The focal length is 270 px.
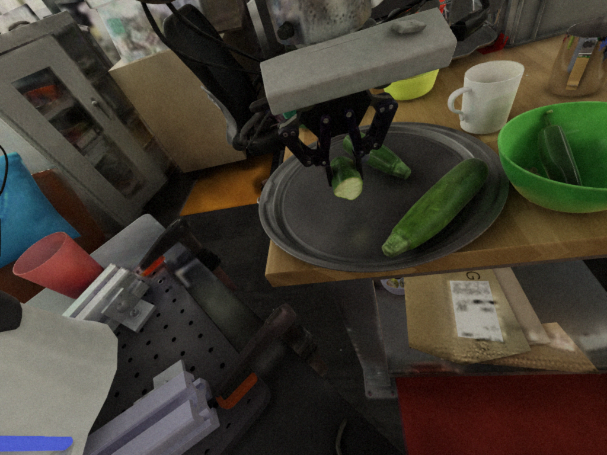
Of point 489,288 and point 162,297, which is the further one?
point 489,288

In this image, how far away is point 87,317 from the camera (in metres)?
0.33

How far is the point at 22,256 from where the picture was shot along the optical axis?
1.357ft

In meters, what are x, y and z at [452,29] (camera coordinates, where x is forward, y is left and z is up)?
(0.192, -0.105, 0.139)

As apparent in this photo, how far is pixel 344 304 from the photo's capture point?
0.47 meters

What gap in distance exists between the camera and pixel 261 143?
1.26 meters

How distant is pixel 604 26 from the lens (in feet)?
1.36

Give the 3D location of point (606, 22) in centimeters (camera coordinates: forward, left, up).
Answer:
(41.2, -45.7, 30.9)

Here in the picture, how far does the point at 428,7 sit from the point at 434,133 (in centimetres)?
29.3

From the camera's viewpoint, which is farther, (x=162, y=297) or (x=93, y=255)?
(x=93, y=255)

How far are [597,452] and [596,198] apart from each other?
2.828 feet

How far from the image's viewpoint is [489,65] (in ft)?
1.39

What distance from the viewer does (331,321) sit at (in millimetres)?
1093

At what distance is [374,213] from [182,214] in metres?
1.74

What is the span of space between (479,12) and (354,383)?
100.5cm

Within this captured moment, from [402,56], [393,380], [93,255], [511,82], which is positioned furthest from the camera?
[393,380]

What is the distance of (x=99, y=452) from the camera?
0.754ft

